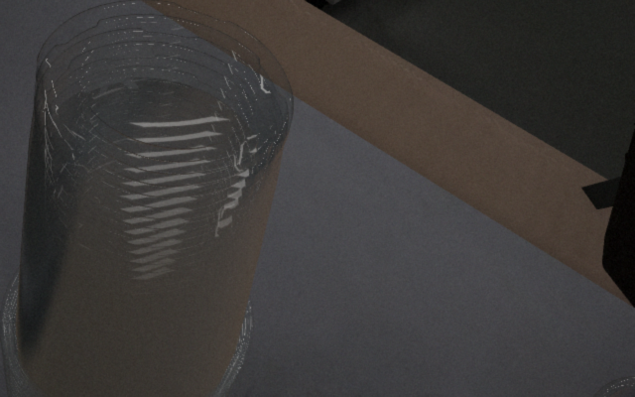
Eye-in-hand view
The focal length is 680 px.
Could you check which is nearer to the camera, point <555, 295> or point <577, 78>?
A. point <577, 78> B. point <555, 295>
B.
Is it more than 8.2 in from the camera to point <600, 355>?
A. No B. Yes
B.
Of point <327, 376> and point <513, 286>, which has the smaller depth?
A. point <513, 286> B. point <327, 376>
B.
